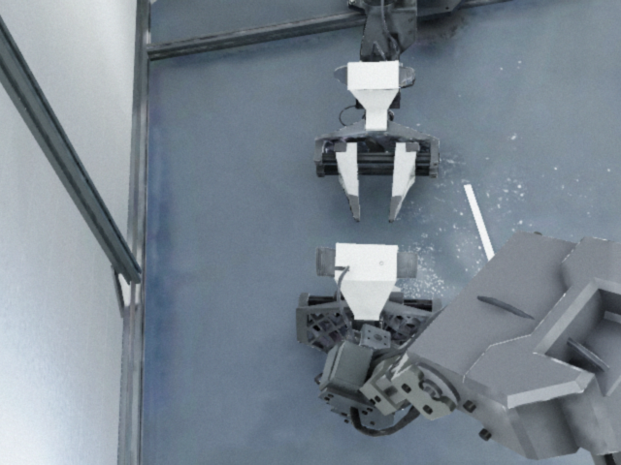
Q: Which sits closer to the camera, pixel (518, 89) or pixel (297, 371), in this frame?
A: pixel (297, 371)
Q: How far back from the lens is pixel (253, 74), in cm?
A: 104.5 cm
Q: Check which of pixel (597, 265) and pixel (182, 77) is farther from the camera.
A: pixel (182, 77)
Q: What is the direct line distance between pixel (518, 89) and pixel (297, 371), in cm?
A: 51.3 cm
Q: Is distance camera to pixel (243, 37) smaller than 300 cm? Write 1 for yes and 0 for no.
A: 1
